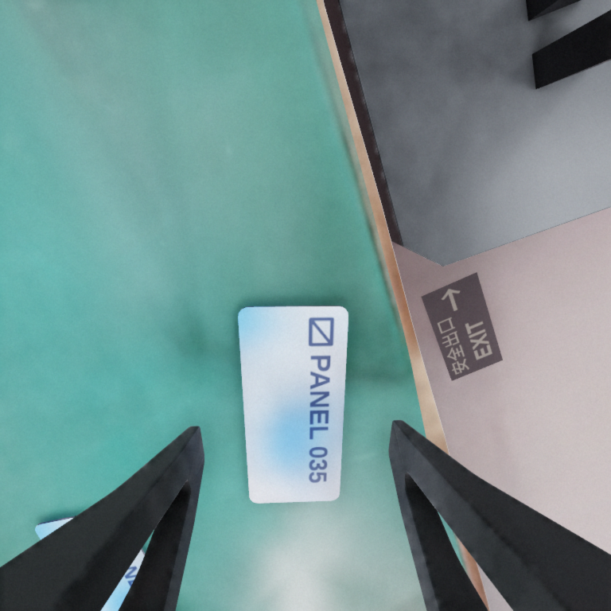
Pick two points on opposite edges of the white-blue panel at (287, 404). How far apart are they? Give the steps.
Actual size ≈ 3.6 cm
Opposite edges: (243, 405), (344, 403)
Size in the image = sqrt((344 - 243)^2 + (405 - 403)^2) = 101 px
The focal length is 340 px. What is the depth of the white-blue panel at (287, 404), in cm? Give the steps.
Depth = focal length * actual size / size in the image = 340 * 3.6 / 101 = 12.1 cm
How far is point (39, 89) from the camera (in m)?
0.09
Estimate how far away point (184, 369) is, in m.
0.12
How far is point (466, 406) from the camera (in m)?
1.01
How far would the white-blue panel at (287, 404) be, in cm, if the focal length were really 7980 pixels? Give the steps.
Depth = focal length * actual size / size in the image = 7980 * 3.6 / 101 = 284.4 cm
